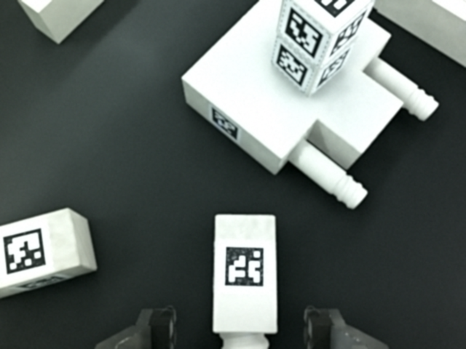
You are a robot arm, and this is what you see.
> Does the extended centerline of the gripper come within 5 centimeters of the white marker cube @ (302, 70)? True or false?
False.
> if the hand moves 4 centimeters straight ahead, does it still fall short of the white pegged block @ (239, 83)
True or false?
True.
> Looking at the image, is point (66, 169) situated on the gripper's left or right?
Left.
> fingertips to the white marker cube @ (302, 70), forward component along the gripper's pointing direction only? Report lengths in centimetres.
3.9 centimeters.
> Are the jaws nearer point (380, 281) or the white rectangular block @ (235, 235)?
The white rectangular block @ (235, 235).
